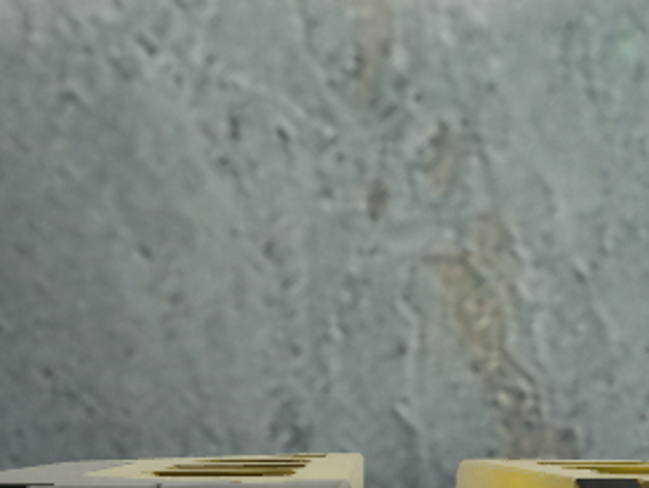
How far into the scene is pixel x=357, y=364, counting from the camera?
Its depth is about 16.2 cm.

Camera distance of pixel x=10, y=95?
About 15.0 cm from the camera.

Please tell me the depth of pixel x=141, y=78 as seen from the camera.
15.0 cm or so.

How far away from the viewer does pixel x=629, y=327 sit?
That's 16.4 cm.

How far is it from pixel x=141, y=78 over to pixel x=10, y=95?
approx 1.5 cm

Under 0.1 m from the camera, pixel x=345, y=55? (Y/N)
N

